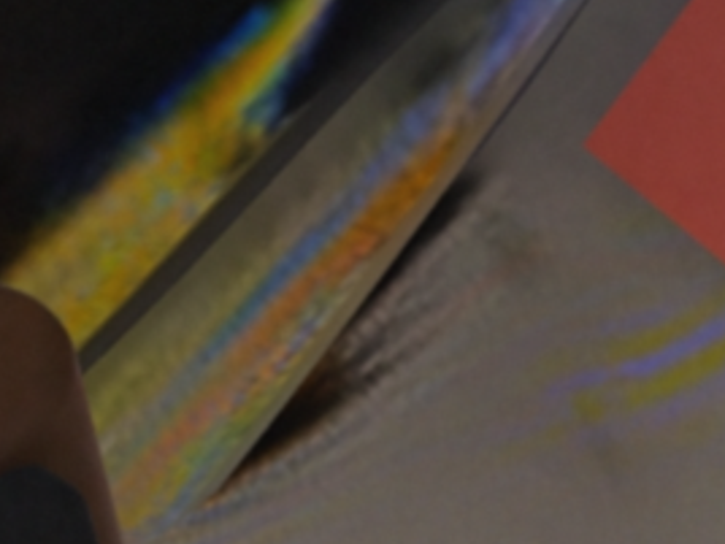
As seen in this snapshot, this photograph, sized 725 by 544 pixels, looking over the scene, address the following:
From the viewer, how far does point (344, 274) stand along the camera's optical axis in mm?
205

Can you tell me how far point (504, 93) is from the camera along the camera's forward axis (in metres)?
0.20

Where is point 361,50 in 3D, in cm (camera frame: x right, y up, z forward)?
(0.0, 1.8, 16.5)

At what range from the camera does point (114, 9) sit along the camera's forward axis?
0.17 meters

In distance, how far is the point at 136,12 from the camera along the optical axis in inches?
6.54

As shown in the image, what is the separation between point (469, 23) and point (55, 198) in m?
0.04

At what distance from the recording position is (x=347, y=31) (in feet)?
0.53

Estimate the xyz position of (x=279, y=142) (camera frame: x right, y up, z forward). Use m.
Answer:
(-0.007, 0.011, 0.176)

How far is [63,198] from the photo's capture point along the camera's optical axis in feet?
0.58

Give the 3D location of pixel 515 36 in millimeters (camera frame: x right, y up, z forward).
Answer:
(14, 22, 187)

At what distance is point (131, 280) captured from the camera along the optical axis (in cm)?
18.2

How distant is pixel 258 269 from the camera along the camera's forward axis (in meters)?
0.21

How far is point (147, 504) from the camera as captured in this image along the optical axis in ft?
0.74
